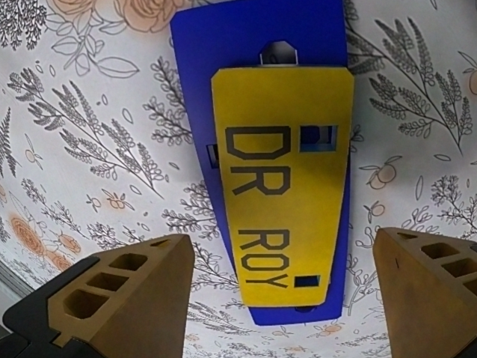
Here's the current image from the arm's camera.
**Question:** Say whether the arm needs to shift left or right to align with the spot at column 456, row 2.
**Answer:** Right.

**Question:** Q: how far are the fingertips from the spot at column 327, row 7? Don't use digits.
**Answer:** Three inches.

**Question:** Can you tell me the distance from the gripper's fingers to the spot at column 326, row 204? Don't use digits.
**Answer:** One inch.

**Question:** The spot at column 456, row 2 — how far ahead of the fingertips along the approach axis? Don't use digits.
**Answer:** One inch.

